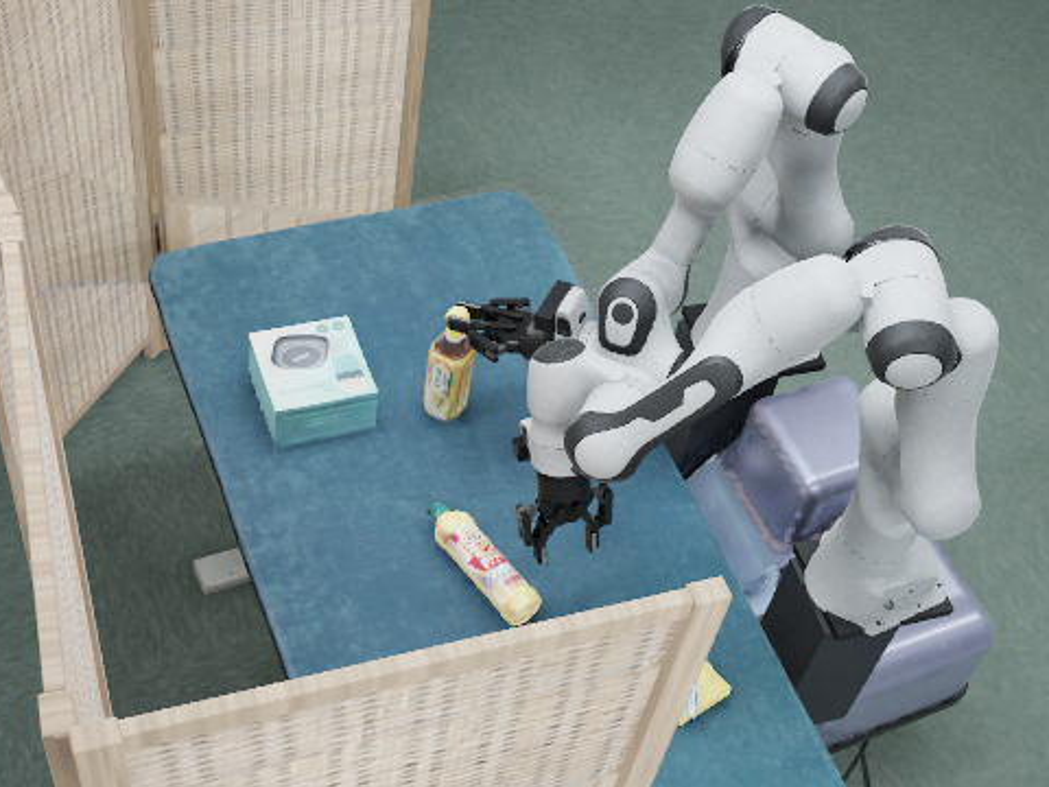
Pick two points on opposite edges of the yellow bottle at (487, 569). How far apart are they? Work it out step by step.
True span ≈ 20.2 cm
Opposite edges: (440, 516), (530, 616)
Span in pixels = √((530 - 440)² + (616 - 516)²) = 135 px
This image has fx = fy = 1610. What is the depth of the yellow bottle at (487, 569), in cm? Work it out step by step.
Distance from the camera = focal length · true span / span in pixels = 1610 · 20.2 / 135 = 240.9 cm
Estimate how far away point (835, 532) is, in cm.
239.9
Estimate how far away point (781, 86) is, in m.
2.16
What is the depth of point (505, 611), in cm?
231.0
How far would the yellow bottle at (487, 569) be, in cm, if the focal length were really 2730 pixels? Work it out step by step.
Distance from the camera = focal length · true span / span in pixels = 2730 · 20.2 / 135 = 408.5 cm
